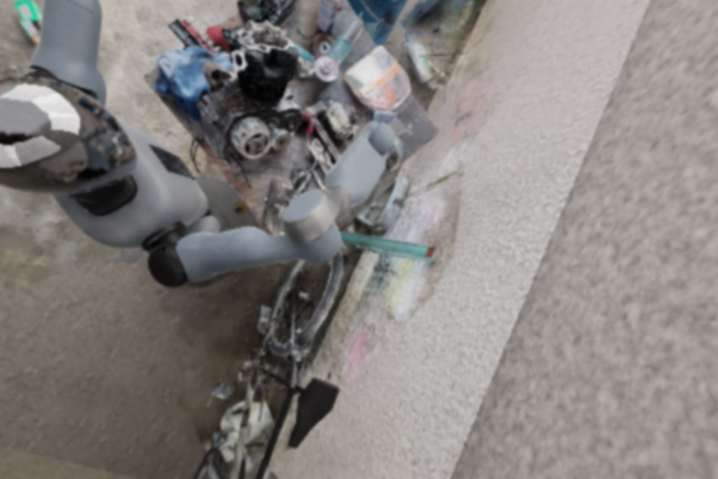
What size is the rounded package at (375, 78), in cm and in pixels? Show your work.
Actual span: about 22.7 cm
Endpoints: (360, 60), (397, 106)
Span in pixels = sqrt((397 - 360)^2 + (106 - 60)^2) = 59 px
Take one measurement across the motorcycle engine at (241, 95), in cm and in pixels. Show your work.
Actual span: about 28.6 cm
Endpoints: (204, 95), (294, 95)
Span in pixels = 294 - 204 = 90 px
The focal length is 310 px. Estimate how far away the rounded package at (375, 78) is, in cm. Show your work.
Depth = focal length * actual span / span in pixels = 310 * 22.7 / 59 = 119.3 cm
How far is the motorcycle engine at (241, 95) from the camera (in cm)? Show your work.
Depth = focal length * actual span / span in pixels = 310 * 28.6 / 90 = 98.5 cm
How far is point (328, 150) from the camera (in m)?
1.233
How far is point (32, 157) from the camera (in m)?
0.382
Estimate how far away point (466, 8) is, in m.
2.197
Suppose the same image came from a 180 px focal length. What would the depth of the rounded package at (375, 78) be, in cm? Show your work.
Depth = focal length * actual span / span in pixels = 180 * 22.7 / 59 = 69.3 cm
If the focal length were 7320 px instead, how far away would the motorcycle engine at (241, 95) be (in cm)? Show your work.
Depth = focal length * actual span / span in pixels = 7320 * 28.6 / 90 = 2326.1 cm
